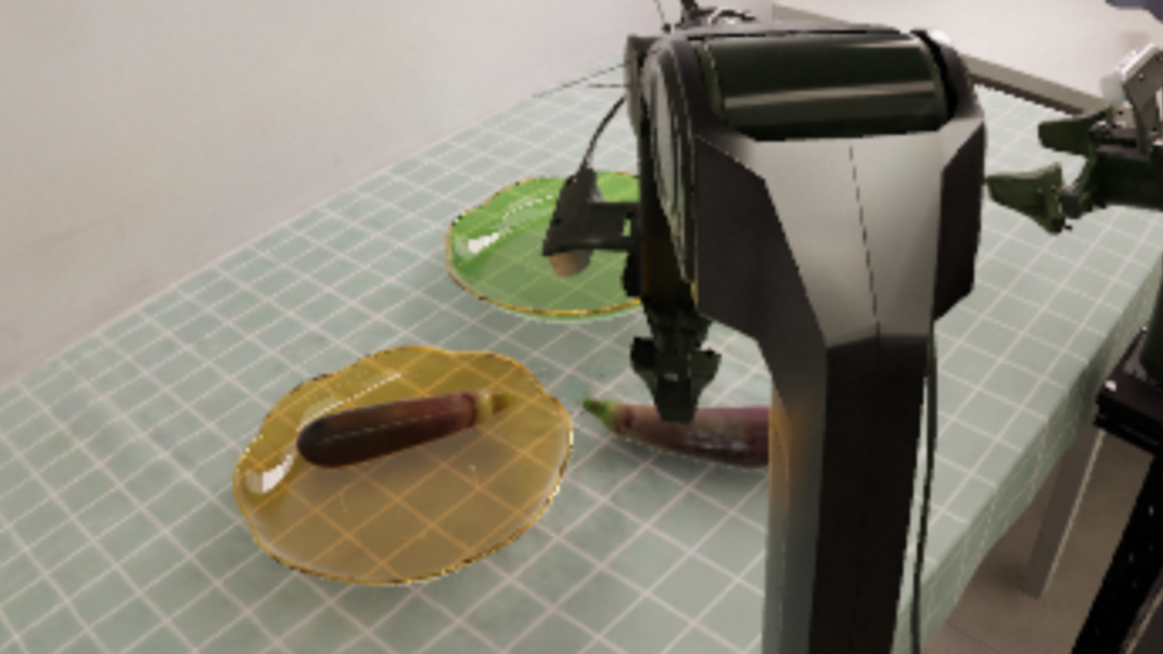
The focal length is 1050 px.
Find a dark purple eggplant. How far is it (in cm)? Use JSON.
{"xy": [423, 423], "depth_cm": 78.0}
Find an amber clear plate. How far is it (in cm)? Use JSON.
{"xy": [308, 510], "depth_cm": 76.0}
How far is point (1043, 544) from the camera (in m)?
1.445
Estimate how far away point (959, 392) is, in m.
0.788
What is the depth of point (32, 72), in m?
0.842
